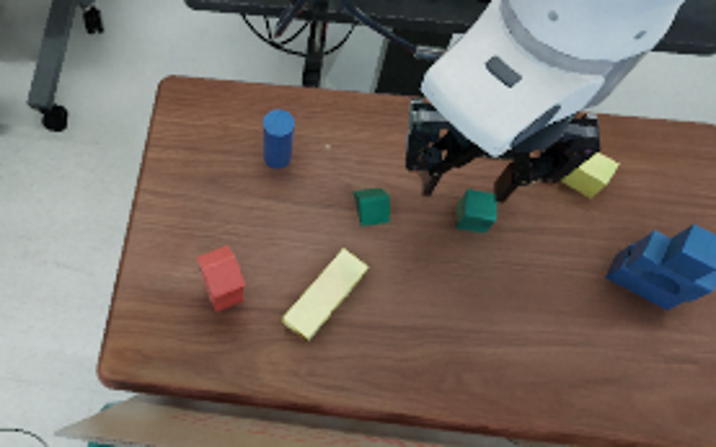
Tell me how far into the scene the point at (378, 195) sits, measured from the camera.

599mm

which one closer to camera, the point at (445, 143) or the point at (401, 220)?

The point at (445, 143)

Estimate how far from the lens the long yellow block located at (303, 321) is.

535mm

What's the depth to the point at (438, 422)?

534mm

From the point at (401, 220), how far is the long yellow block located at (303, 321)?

148mm

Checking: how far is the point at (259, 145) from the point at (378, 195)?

135mm

